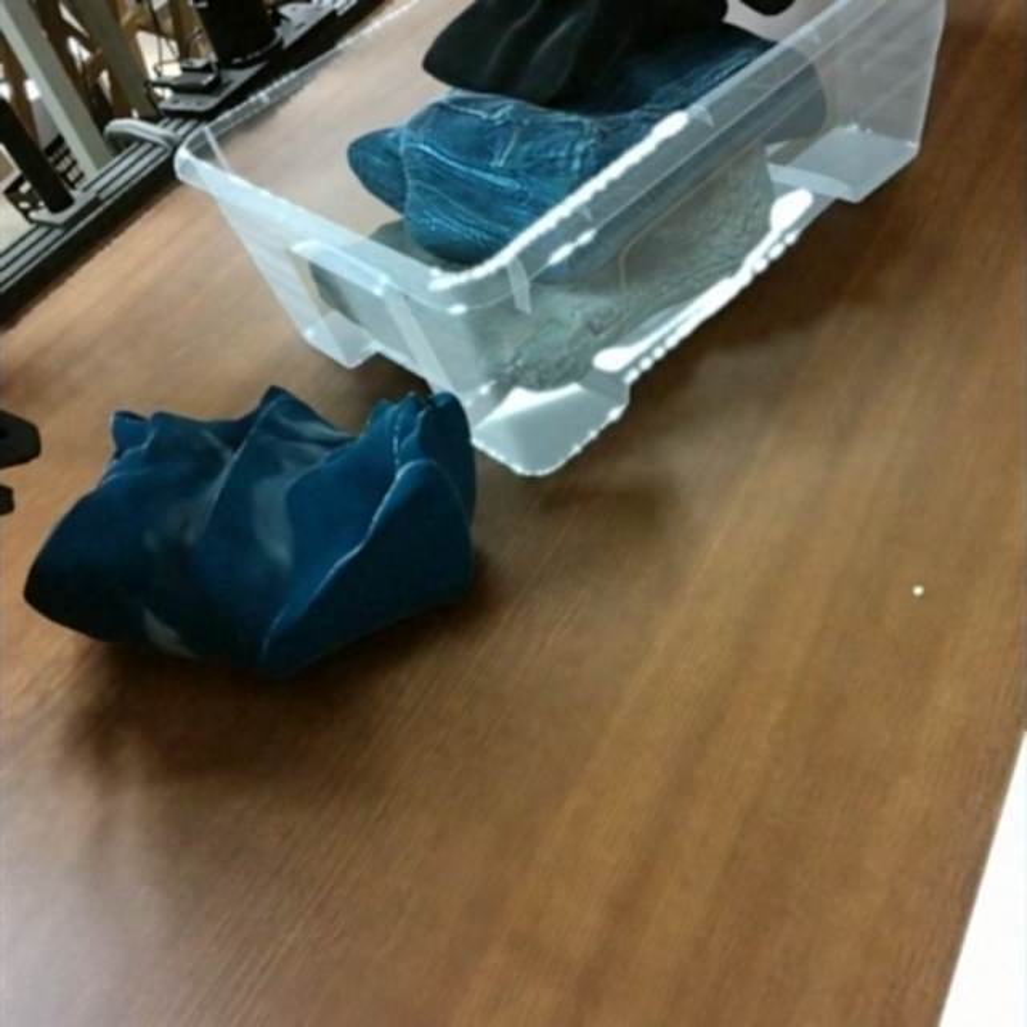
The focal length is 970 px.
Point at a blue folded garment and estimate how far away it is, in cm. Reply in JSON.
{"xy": [357, 546], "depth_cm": 42.4}
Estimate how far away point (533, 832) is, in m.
0.379
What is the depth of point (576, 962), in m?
0.344
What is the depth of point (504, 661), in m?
0.434
